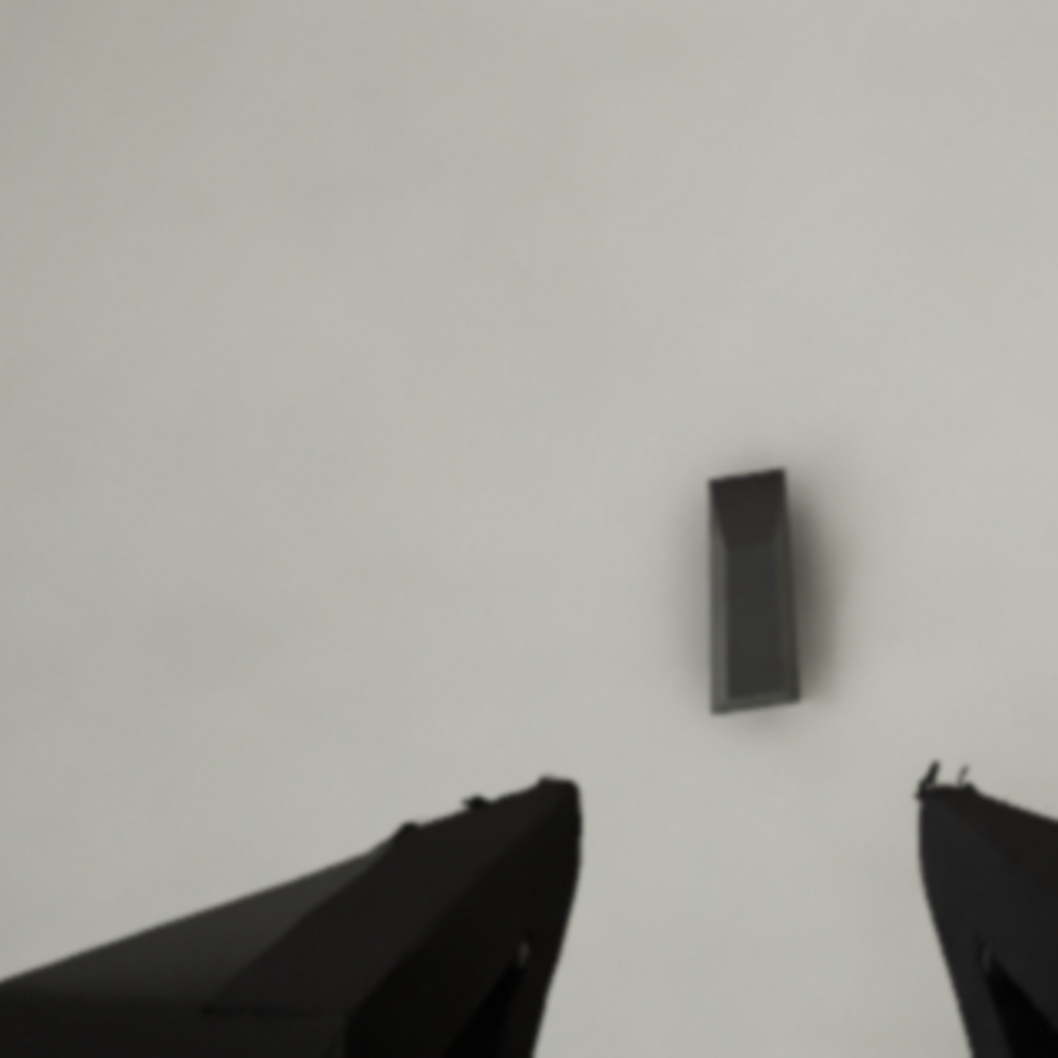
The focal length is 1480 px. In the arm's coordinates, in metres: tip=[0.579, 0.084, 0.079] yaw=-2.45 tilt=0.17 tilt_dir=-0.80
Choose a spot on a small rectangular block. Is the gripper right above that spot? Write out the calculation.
Small rectangular block: pixel (758, 639)
Spot straight below the gripper: (746, 613)
Gap right in the picture ≈ 0.002 m
Gap up in the picture ≈ -0.004 m
Picture right, in the arm's axes = (cos(yaw), sin(yaw)) = (cos(-2.45), sin(-2.45)) = (-0.770, -0.638)
Picture up, in the arm's axes = (-sin(yaw), cos(yaw)) = (0.638, -0.770)
Move = gap right · picture right + gap up · picture up = 0.002 · (-0.770, -0.638) + (-0.004) · (0.638, -0.770) = (-0.004, 0.002) m
Goal = tip + move = (0.579, 0.084) + (-0.004, 0.002) = (0.575, 0.086) m
Distance to move = √((-0.004)² + 0.002²) = 0.004 m
Lined up (within 0.02 m)? 0.004 < 0.02, so yes
